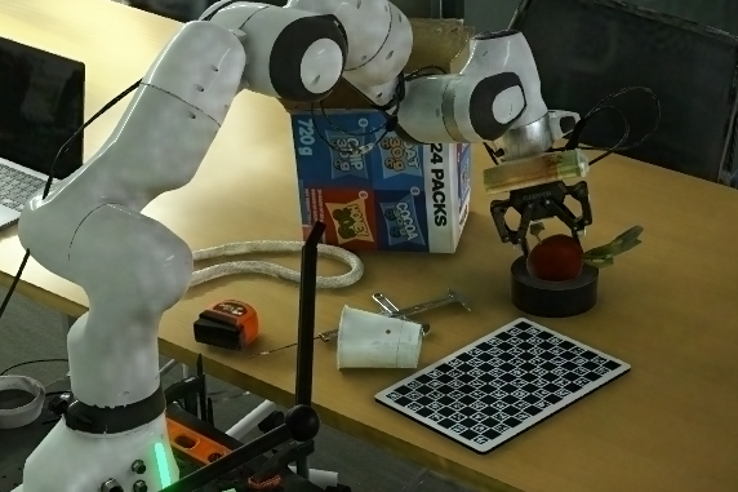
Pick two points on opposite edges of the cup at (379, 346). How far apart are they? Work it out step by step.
Actual span ≈ 7.2 cm
Edges: (379, 315), (379, 367)
Span in the image = 367 - 315 = 52 px
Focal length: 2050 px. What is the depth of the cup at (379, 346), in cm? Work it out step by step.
Depth = focal length * actual span / span in the image = 2050 * 7.2 / 52 = 283.8 cm
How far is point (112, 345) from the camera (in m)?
2.444
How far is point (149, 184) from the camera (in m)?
2.448
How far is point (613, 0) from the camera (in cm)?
349.4
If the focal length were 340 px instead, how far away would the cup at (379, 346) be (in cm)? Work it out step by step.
Depth = focal length * actual span / span in the image = 340 * 7.2 / 52 = 47.1 cm
